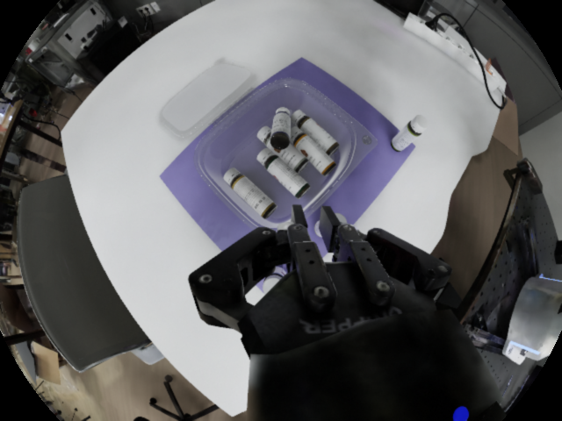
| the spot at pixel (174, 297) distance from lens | 27 cm. |
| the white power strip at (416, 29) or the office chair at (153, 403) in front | The white power strip. |
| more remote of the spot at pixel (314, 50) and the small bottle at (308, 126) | The spot at pixel (314, 50). |
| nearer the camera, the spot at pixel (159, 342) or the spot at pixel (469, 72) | The spot at pixel (159, 342). |
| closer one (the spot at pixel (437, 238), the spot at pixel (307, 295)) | The spot at pixel (307, 295). |
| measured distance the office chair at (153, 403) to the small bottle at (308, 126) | 176 cm. |
